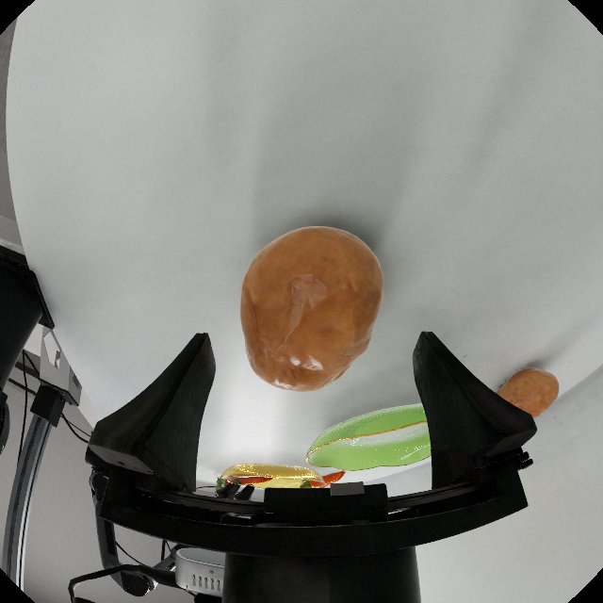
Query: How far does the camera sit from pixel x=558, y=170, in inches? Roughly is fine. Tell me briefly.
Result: Pixel x=558, y=170 appears at a camera distance of 4 inches.
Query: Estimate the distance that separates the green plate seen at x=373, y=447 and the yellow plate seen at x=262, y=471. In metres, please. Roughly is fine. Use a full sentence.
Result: From the green plate seen at x=373, y=447 to the yellow plate seen at x=262, y=471 it is 0.23 metres.
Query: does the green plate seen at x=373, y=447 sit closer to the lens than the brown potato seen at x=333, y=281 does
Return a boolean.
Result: False
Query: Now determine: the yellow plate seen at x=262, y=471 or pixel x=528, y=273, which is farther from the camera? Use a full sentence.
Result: Between the yellow plate seen at x=262, y=471 and pixel x=528, y=273, the more distant from the lens is the yellow plate seen at x=262, y=471.
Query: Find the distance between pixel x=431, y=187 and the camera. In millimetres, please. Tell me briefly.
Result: Measured from the camera, pixel x=431, y=187 is 114 millimetres away.
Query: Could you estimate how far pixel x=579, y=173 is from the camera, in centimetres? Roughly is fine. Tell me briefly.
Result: In camera coordinates, pixel x=579, y=173 has a depth of 9 centimetres.
